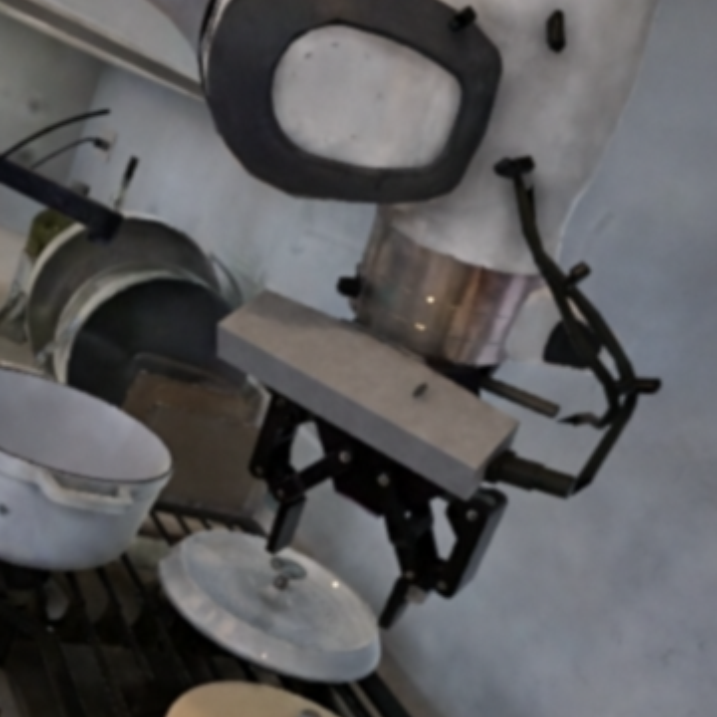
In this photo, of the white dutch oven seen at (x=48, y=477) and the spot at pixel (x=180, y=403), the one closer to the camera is the white dutch oven seen at (x=48, y=477).
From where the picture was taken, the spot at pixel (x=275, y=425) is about 19 inches away.
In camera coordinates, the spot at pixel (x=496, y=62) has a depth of 14 inches.
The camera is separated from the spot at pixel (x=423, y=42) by 13 inches.
